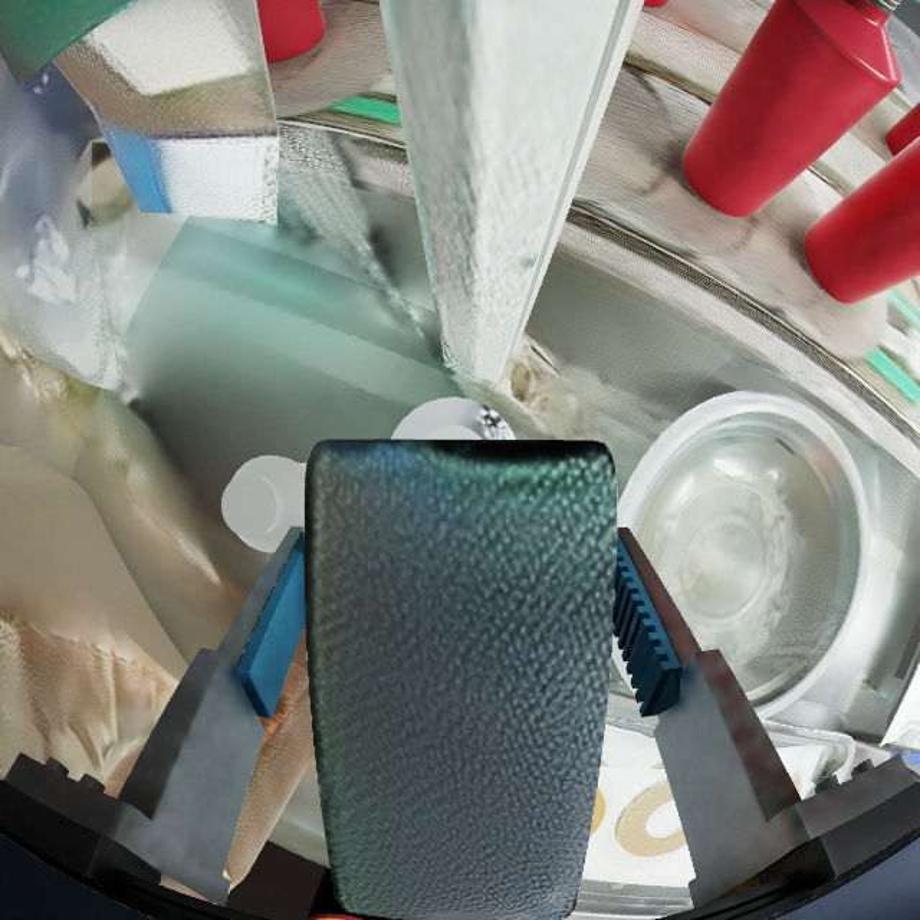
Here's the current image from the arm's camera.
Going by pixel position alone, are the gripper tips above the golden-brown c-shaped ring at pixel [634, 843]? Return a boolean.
True.

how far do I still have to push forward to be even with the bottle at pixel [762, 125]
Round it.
0.14 meters.

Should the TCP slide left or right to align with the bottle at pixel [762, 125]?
Right.

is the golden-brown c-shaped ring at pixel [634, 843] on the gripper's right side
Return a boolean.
True

